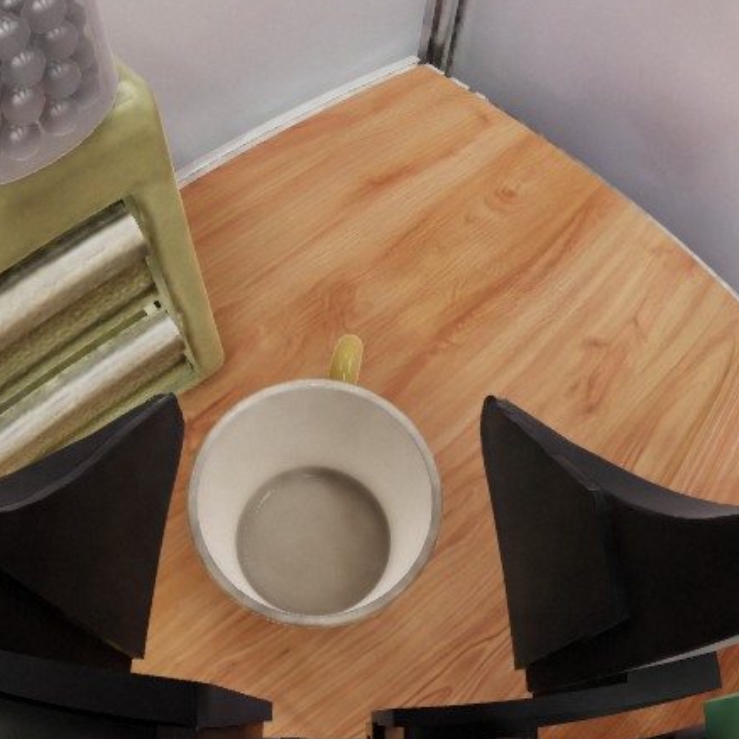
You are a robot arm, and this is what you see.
Q1. Along the viewing direction, how far away is the mug located at (274, 538)?
A: 238 millimeters
B: 397 millimeters
A1. A

Q2. How far does the mug located at (274, 538) sit from pixel (306, 332)?
A: 362 millimeters
B: 114 millimeters
C: 645 millimeters
D: 204 millimeters
A2. B

Q3. How far does pixel (354, 191) lie from the point of view of this shot?
A: 546 millimeters
B: 349 millimeters
A3. B

Q4. how far away is pixel (237, 19) from the camera in this shot
A: 322 millimeters
B: 1218 millimeters
C: 2369 millimeters
D: 627 millimeters
A4. A

Q5. Less than 120 millimeters from the camera: is that where pixel (728, 482) is?
A: No
B: Yes
A5. A

